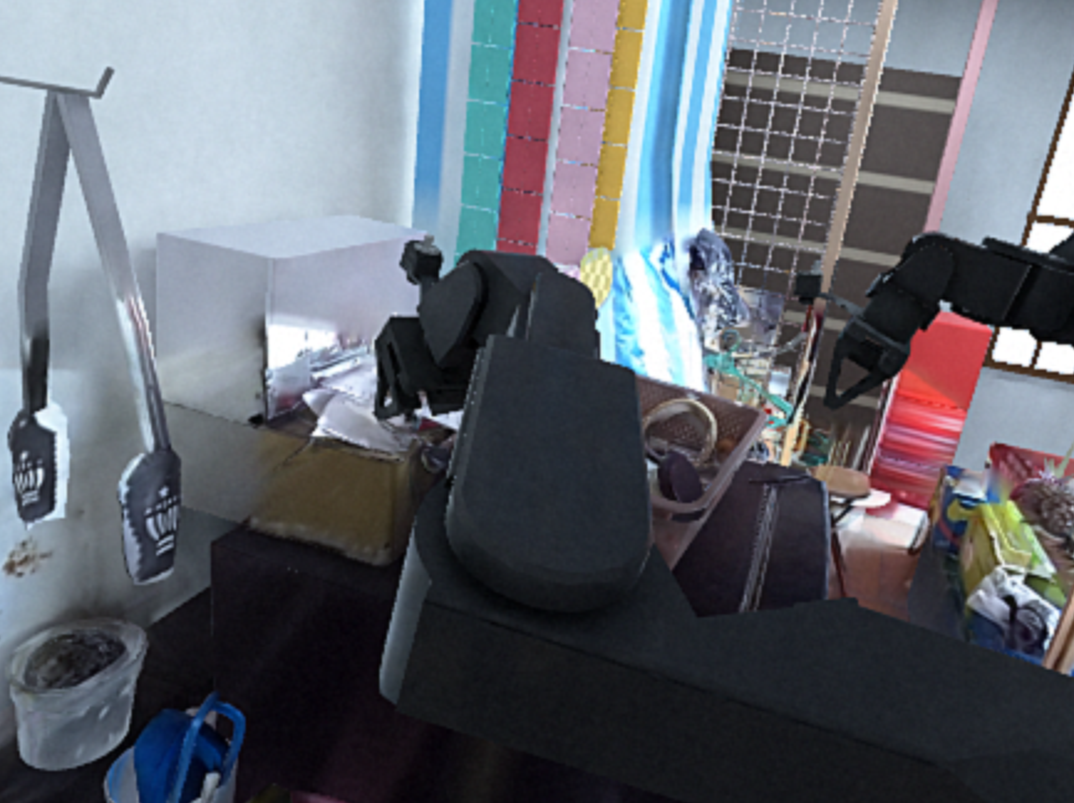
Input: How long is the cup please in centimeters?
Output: Best guess, 11 cm.
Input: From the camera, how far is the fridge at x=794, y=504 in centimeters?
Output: Around 95 cm.
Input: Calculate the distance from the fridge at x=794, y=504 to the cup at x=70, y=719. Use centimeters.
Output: It's about 73 cm.
